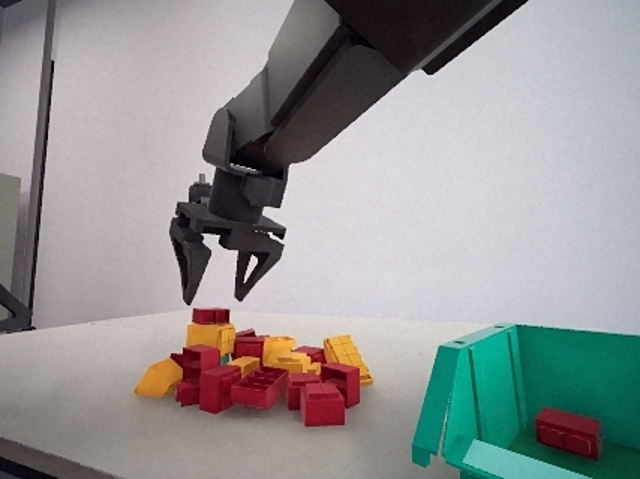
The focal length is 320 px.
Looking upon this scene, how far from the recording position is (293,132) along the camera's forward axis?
0.241 m

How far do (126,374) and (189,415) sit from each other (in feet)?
0.526

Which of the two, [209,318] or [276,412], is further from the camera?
[209,318]

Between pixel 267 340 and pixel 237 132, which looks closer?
pixel 237 132

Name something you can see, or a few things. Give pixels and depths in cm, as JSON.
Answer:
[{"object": "long red block", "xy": [252, 395], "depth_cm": 26.7}]

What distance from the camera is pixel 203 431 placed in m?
0.243

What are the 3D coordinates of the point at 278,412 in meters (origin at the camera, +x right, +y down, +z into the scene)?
(-0.037, 0.151, 0.280)

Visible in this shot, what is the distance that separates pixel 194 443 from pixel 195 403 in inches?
2.74

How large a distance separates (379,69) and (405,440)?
24.7 centimetres

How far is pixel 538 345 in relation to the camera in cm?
27.1

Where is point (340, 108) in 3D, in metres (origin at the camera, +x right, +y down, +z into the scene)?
(0.013, -0.086, 0.214)

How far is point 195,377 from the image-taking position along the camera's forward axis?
312 millimetres

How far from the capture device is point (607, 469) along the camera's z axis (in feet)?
0.665

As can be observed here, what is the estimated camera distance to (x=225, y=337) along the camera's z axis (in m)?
0.336

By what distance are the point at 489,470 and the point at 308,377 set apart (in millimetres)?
177

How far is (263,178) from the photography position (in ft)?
1.010

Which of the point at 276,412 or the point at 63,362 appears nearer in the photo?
the point at 276,412

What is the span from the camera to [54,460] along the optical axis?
0.216 meters
